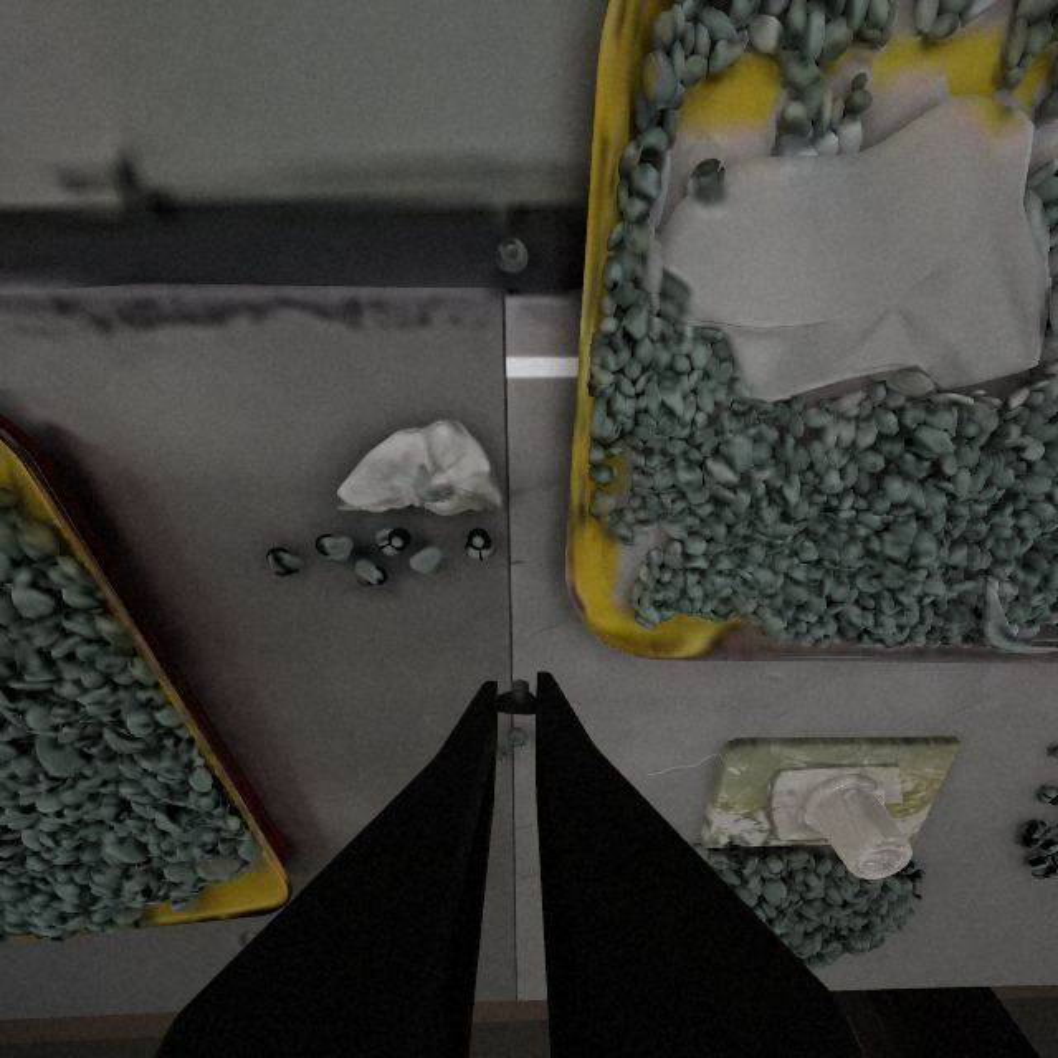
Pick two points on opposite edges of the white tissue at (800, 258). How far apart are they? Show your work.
True size ≈ 10.1 cm
Edges: (662, 273), (1031, 233)
Size in the image = sqrt((1031 - 662)^2 + (273 - 233)^2) = 371 px
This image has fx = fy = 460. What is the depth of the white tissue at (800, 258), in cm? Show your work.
Distance = focal length * true size / size in the image = 460 * 10.1 / 371 = 12.5 cm
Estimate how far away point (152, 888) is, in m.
0.206
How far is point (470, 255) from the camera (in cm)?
13.4
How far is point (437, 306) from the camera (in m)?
0.137
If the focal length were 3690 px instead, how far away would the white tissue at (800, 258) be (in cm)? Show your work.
Distance = focal length * true size / size in the image = 3690 * 10.1 / 371 = 100.5 cm
